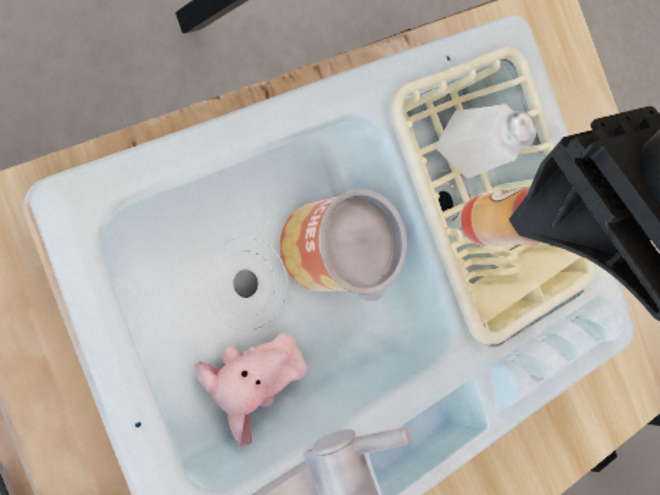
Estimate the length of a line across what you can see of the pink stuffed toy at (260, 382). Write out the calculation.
Real span ≈ 6.1 cm
Opposite edges: (219, 405), (303, 359)
Span in pixels = √((303 − 219)² + (405 − 359)²) = 96 px
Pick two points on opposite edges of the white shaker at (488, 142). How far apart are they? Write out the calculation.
Real span ≈ 4.7 cm
Opposite edges: (474, 108), (498, 166)
Span in pixels = √((498 − 474)² + (166 − 108)²) = 63 px
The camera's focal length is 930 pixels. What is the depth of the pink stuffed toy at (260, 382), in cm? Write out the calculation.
Distance = focal length × real span / span in pixels = 930 × 6.1 / 96 = 59.1 cm
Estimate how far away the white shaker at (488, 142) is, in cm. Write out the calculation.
Distance = focal length × real span / span in pixels = 930 × 4.7 / 63 = 69.4 cm
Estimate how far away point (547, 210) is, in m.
0.512
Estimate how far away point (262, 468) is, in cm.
53.5
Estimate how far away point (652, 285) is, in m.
0.440
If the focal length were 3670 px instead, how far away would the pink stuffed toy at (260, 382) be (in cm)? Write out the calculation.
Distance = focal length × real span / span in pixels = 3670 × 6.1 / 96 = 233.2 cm
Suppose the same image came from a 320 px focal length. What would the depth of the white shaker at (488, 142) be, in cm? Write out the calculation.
Distance = focal length × real span / span in pixels = 320 × 4.7 / 63 = 23.9 cm
